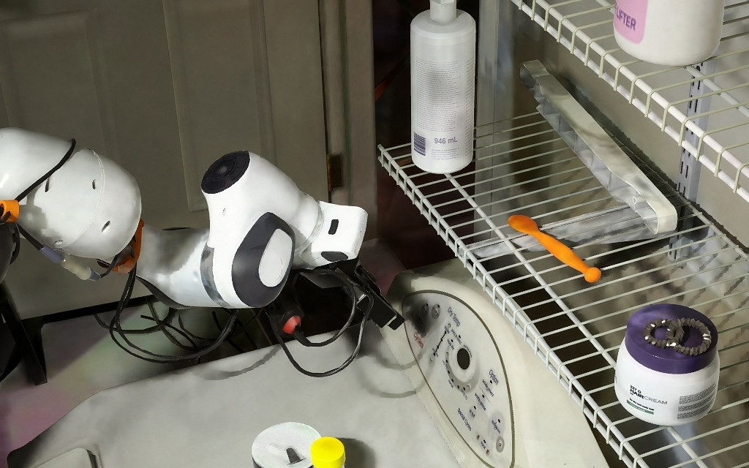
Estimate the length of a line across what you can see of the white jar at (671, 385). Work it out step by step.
True size ≈ 10.1 cm
Edges: (614, 378), (716, 391)
Size in pixels = √((716 - 614)² + (391 - 378)²) = 103 px
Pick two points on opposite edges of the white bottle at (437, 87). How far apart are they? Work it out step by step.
True size ≈ 8.0 cm
Edges: (411, 87), (474, 87)
Size in pixels = 474 - 411 = 63 px
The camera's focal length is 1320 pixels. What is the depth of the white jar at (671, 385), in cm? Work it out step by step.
Depth = focal length · true size / size in pixels = 1320 · 10.1 / 103 = 129.4 cm
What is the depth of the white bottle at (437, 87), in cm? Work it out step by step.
Depth = focal length · true size / size in pixels = 1320 · 8.0 / 63 = 167.6 cm
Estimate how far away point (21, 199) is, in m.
1.251
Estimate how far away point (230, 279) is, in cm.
149.3
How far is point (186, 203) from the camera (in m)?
3.111
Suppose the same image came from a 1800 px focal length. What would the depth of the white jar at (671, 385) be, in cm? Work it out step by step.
Depth = focal length · true size / size in pixels = 1800 · 10.1 / 103 = 176.5 cm
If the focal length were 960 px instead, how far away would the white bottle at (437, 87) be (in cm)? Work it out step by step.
Depth = focal length · true size / size in pixels = 960 · 8.0 / 63 = 121.9 cm
